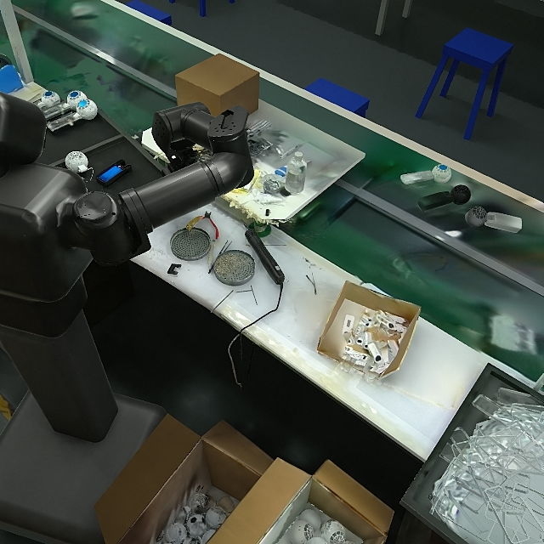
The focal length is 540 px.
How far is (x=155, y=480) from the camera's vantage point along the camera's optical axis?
4.918 feet

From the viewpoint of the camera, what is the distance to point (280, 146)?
1.761 meters

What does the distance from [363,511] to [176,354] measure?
1075 millimetres

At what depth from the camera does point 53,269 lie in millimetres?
1023

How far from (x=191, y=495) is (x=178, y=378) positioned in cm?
50.2

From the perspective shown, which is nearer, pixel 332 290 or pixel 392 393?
pixel 392 393

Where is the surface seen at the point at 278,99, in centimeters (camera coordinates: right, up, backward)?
(2.5, 66.6, -209.7)

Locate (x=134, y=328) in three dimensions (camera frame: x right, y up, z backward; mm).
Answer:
(-567, -234, -2249)

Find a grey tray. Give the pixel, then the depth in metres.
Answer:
[244,277], 1.492 metres

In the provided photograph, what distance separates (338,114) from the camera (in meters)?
2.049

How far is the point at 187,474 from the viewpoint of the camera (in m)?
1.611

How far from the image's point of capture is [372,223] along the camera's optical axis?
1.673 metres

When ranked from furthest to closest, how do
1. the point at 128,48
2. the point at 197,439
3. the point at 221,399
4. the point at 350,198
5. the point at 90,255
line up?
the point at 128,48, the point at 221,399, the point at 350,198, the point at 197,439, the point at 90,255

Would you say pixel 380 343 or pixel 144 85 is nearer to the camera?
pixel 380 343

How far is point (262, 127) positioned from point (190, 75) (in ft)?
0.918

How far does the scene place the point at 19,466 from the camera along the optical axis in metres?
1.611

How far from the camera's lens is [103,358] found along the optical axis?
2.151 m

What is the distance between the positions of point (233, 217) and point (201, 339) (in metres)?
0.744
